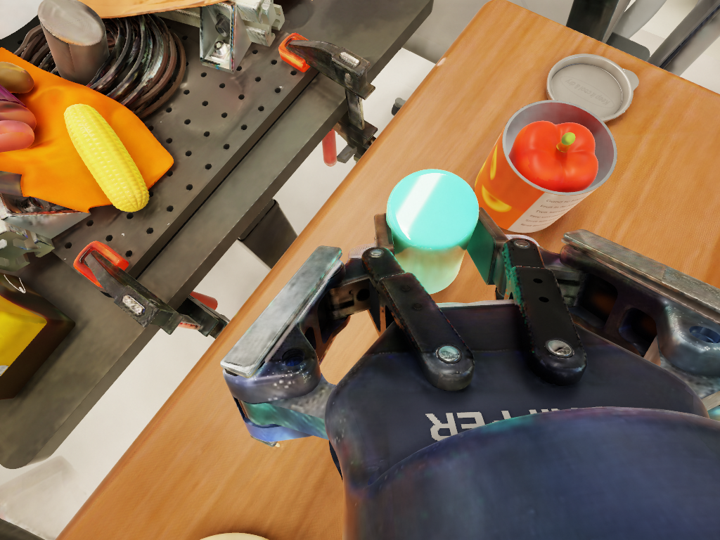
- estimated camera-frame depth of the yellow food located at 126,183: 26.5 centimetres
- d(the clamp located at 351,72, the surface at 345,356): 23.7 centimetres
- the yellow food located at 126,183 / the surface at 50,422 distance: 19.8 centimetres
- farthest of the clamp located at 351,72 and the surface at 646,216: The clamp located at 351,72
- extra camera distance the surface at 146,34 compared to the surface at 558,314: 22.0 centimetres
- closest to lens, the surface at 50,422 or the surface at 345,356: The surface at 345,356
